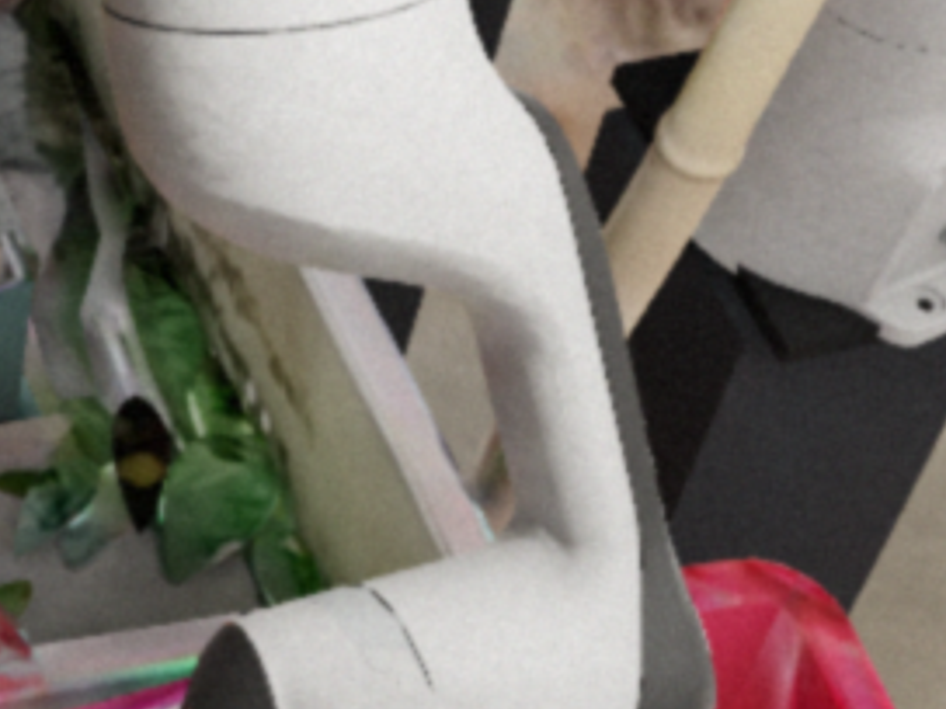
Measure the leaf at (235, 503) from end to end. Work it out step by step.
Real size ≈ 4.9 cm
Edge pixels: (164, 503), (277, 503)
Size in pixels = 277 − 164 = 113 px
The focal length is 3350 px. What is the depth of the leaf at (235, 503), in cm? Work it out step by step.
Depth = focal length × real size / size in pixels = 3350 × 4.9 / 113 = 145.3 cm
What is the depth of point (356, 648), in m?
1.07
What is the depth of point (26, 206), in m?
1.51
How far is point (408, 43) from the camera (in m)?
0.98
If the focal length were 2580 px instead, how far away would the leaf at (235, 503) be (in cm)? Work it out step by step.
Depth = focal length × real size / size in pixels = 2580 × 4.9 / 113 = 111.9 cm
